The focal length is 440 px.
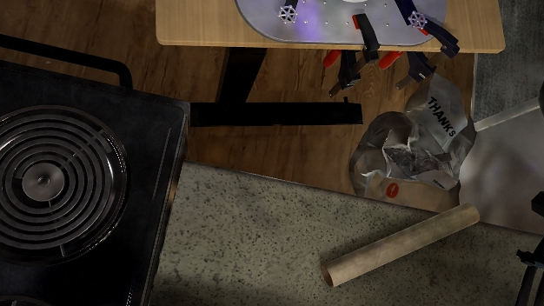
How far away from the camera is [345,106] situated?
1611mm

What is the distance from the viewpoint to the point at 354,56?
34.90 inches

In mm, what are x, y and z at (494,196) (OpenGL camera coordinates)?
(648, -127, -1271)

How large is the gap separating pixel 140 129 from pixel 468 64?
1.63 meters

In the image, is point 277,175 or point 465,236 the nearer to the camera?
point 465,236

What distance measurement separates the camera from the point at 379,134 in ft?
4.49

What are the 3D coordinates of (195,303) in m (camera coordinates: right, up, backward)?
(-0.113, -0.222, -0.661)

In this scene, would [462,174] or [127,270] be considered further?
[462,174]

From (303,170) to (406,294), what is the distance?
0.93m

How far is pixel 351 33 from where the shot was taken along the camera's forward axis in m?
0.82

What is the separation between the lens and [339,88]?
38.13 inches

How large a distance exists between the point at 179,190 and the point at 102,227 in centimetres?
12.3

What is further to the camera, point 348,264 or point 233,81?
point 233,81

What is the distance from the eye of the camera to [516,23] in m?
1.95

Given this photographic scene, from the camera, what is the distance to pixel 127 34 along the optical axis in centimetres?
161.6

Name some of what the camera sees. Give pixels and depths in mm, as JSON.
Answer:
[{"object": "brown cardboard tube", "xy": [341, 265], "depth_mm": 670}]

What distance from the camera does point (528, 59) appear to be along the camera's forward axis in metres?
1.92

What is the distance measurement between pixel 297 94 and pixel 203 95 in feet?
1.16
